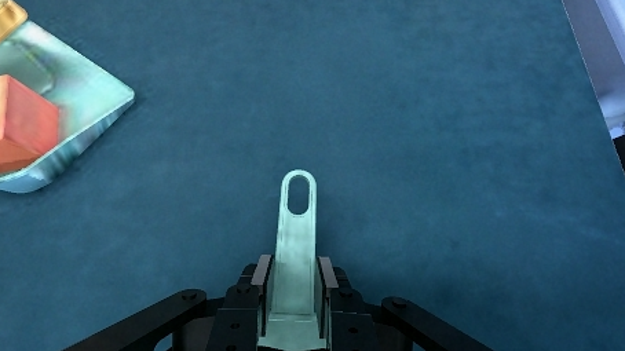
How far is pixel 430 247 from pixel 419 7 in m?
0.219

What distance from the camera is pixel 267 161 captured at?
235 mm

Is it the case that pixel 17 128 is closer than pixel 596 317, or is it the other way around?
pixel 17 128

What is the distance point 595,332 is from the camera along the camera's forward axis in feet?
0.696

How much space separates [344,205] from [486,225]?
107 mm

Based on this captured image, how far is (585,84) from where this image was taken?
27.0 cm

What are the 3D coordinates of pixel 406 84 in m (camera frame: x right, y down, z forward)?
(0.080, -0.078, 0.261)

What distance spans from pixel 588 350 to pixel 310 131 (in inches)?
9.70

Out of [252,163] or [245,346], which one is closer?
[245,346]

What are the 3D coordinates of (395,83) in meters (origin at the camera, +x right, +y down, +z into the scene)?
(0.071, -0.079, 0.261)

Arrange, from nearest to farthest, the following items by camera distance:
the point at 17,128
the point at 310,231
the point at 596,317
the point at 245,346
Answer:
the point at 245,346
the point at 310,231
the point at 17,128
the point at 596,317

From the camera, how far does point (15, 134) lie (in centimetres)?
18.9

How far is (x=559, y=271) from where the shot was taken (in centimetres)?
22.3

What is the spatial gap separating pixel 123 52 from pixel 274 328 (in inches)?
10.29

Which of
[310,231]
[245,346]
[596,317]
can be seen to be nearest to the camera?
[245,346]

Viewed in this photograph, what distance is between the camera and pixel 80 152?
225 mm

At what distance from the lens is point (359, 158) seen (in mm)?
239

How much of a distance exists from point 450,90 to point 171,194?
24.6cm

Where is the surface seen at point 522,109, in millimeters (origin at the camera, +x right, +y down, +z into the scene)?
(175, -55, 260)

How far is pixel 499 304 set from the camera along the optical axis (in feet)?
0.701

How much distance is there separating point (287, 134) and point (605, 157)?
25.6cm

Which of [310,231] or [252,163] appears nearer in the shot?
[310,231]

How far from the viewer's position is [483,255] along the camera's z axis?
8.78 inches
